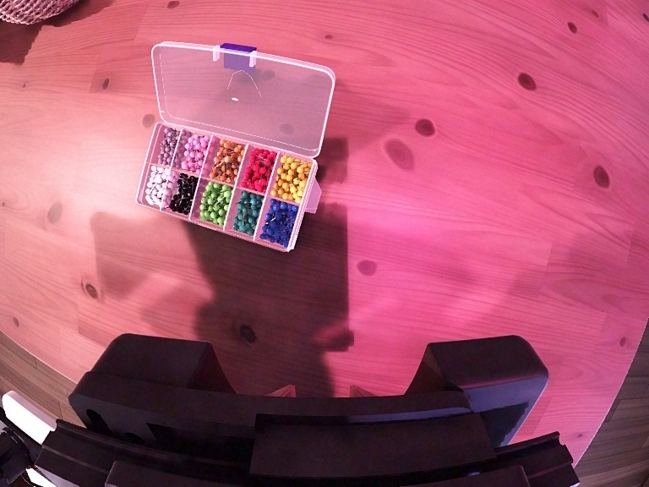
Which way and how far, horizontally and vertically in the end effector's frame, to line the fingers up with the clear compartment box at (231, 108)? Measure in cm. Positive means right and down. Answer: [-5.9, -12.9]
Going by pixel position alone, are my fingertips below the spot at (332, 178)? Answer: Yep.
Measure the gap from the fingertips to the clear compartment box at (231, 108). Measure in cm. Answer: 17.6
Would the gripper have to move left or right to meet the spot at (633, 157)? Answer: right
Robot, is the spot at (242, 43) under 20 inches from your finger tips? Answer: Yep.
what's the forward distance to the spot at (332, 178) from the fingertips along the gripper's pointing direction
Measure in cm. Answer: 11.7
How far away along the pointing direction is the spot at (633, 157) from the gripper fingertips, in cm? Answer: 11.7
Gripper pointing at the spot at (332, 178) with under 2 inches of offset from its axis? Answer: Nope.
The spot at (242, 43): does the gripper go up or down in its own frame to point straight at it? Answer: up
